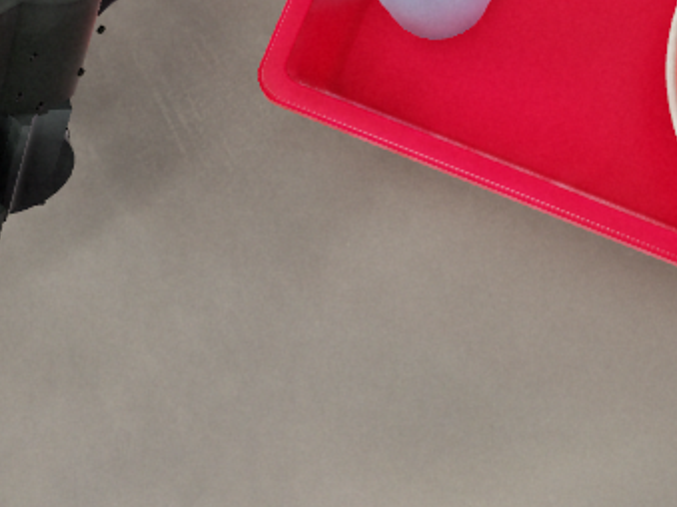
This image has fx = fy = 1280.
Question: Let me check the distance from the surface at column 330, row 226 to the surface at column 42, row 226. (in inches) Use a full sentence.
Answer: The 3D distance between the surface at column 330, row 226 and the surface at column 42, row 226 comes to 6.2 inches.

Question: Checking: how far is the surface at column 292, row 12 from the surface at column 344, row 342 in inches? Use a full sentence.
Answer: A straight line from the surface at column 292, row 12 to the surface at column 344, row 342 would be 6.9 inches long.

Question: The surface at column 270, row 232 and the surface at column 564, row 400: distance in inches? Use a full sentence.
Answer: A string stretched from the surface at column 270, row 232 to the surface at column 564, row 400 would measure 6.8 inches.

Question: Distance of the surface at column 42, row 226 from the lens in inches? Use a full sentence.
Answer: The distance between the lens and the surface at column 42, row 226 is 27.1 inches.

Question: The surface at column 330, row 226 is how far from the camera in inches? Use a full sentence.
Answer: By my estimate, the surface at column 330, row 226 is 26.5 inches from the camera.

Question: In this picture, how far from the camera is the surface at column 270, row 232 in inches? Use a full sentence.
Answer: The surface at column 270, row 232 has a depth from the camera of 26.6 inches.

